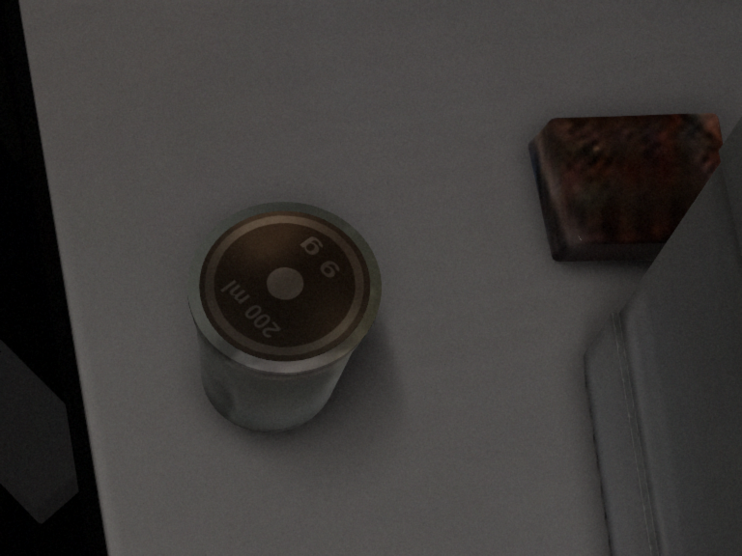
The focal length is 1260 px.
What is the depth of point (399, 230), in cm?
34.8
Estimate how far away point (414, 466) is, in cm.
31.6
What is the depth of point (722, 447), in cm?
24.7
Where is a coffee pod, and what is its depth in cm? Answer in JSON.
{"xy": [270, 304], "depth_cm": 28.0}
